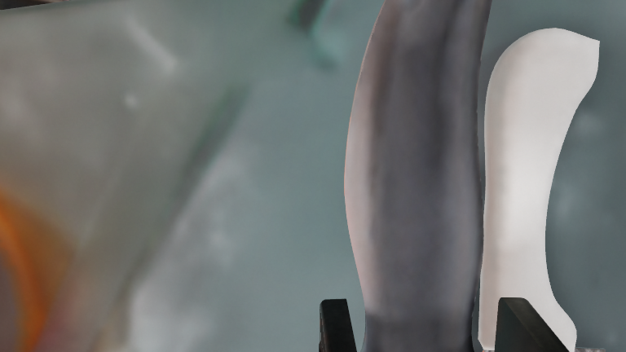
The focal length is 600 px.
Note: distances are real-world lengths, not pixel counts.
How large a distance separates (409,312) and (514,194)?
0.104m

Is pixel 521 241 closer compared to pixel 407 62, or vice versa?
pixel 407 62

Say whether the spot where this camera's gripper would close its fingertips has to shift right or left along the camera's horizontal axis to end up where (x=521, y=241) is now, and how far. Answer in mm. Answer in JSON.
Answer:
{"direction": "right", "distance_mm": 52}

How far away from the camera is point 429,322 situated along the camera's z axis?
14.7cm

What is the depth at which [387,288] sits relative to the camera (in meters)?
0.145

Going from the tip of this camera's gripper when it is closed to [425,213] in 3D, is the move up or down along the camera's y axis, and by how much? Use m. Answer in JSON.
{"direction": "up", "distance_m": 0.033}

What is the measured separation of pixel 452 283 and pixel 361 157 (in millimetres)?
38

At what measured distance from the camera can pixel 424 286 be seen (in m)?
0.145

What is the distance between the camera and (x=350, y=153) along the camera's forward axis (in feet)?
0.472

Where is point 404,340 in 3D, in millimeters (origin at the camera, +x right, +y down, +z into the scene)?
(23, 41, 148)

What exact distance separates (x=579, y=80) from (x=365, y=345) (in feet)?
0.438

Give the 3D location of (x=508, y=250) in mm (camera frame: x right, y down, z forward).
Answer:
(77, 29, 235)

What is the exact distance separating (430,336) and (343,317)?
0.022 meters

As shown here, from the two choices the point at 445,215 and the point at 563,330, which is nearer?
the point at 445,215

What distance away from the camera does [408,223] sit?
0.142 metres

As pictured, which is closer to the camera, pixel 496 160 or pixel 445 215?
pixel 445 215

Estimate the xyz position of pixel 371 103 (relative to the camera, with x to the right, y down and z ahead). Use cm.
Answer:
(1.3, -1.7, 13.8)

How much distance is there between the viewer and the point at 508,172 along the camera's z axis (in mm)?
229

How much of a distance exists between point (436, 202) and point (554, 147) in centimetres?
10.9

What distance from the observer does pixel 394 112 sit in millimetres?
137

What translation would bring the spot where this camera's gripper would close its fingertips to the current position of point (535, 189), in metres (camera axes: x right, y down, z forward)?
(0.056, -0.037, 0.064)

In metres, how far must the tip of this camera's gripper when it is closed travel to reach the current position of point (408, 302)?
0.024

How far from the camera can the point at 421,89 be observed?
0.136 metres

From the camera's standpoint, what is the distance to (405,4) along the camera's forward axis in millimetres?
134

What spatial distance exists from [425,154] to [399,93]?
0.015m
